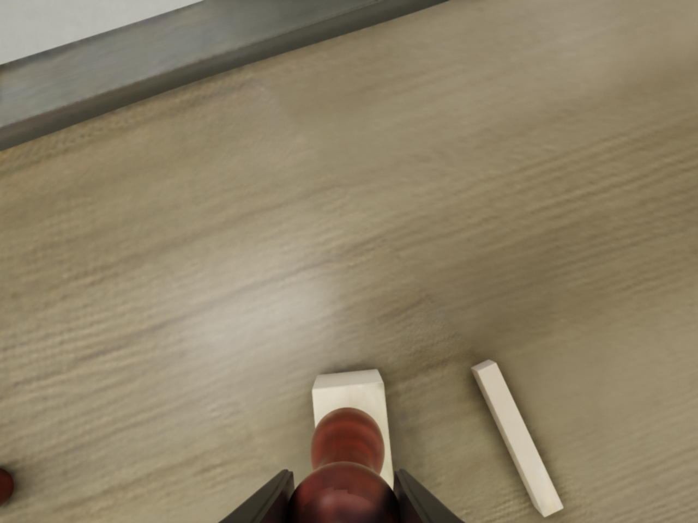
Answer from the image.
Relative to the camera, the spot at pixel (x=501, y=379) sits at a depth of 18.4 cm.
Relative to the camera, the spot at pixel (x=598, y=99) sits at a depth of 20.5 cm.
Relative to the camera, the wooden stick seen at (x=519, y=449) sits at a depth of 18.1 cm.
